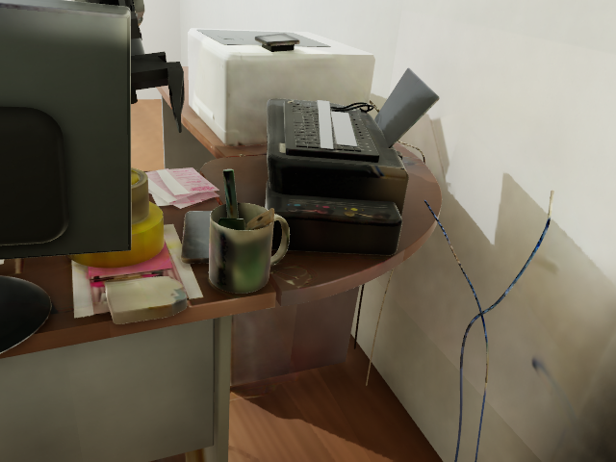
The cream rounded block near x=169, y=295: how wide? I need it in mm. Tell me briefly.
Somewhere near 89 mm.

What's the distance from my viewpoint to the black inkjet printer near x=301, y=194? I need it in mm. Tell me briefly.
Maybe 816 mm.

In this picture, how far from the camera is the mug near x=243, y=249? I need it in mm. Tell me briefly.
647 mm.

